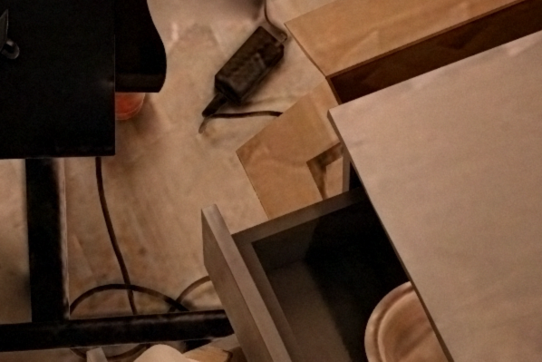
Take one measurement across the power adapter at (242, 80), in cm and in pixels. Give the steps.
True size: about 5.5 cm
Edge pixels: (223, 64), (254, 90)
Size in pixels = sqrt((254 - 223)^2 + (90 - 64)^2) = 40 px
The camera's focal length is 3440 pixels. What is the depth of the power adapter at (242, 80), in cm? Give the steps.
Distance from the camera = focal length * true size / size in pixels = 3440 * 5.5 / 40 = 473.0 cm
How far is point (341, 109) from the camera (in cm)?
369.6
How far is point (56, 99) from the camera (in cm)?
392.4
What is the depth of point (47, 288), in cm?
443.8
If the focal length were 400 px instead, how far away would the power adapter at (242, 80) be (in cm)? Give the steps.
Distance from the camera = focal length * true size / size in pixels = 400 * 5.5 / 40 = 55.0 cm
